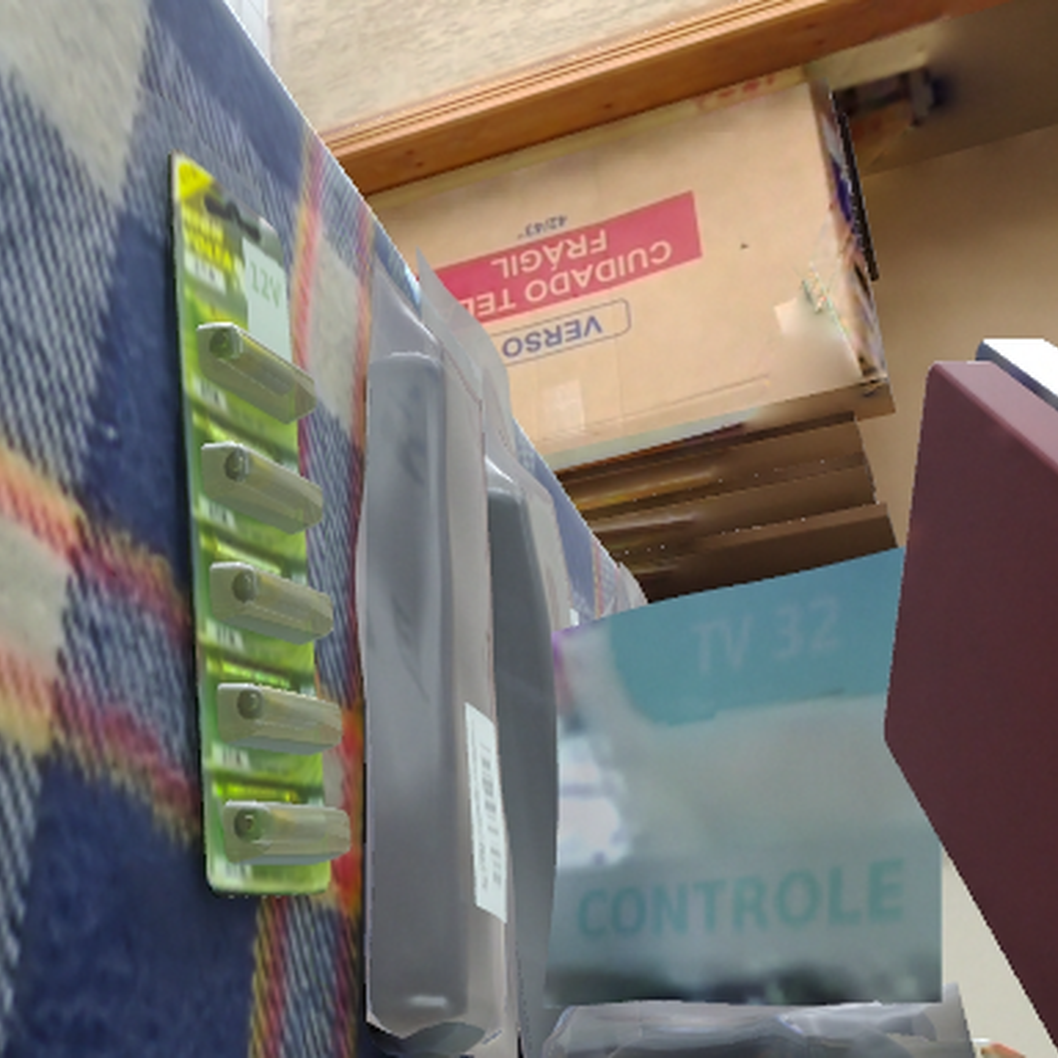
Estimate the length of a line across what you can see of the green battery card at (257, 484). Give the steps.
Actual span ≈ 15.1 cm
Endpoints: (242, 204), (279, 894)
Span in the image = √((279 - 242)² + (894 - 204)²) = 691 px
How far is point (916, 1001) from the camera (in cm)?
13.9
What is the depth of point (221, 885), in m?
0.251
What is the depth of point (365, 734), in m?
0.323
